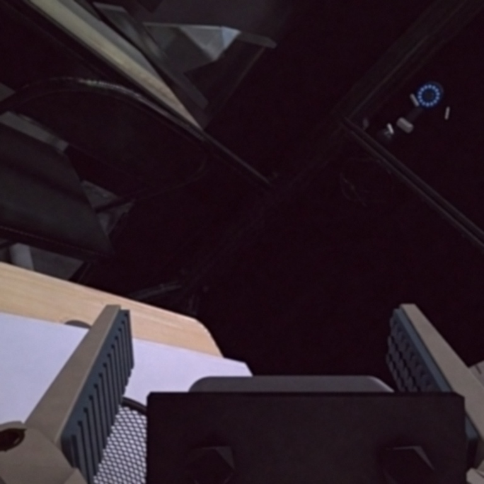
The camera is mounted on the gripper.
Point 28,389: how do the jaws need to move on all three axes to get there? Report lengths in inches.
Left: 6.5 inches, down: 6.2 inches, forward: 7.0 inches.
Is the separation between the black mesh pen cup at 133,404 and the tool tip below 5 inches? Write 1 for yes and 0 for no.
0
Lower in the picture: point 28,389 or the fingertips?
Point 28,389.
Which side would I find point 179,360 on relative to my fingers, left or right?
Left.
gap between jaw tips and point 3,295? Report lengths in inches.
Approximately 15.5 inches.
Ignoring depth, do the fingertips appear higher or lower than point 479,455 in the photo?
Higher.
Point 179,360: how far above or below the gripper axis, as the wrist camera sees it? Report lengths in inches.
Down: 9.6 inches.
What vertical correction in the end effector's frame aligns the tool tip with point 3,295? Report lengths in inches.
Down: 5.4 inches.
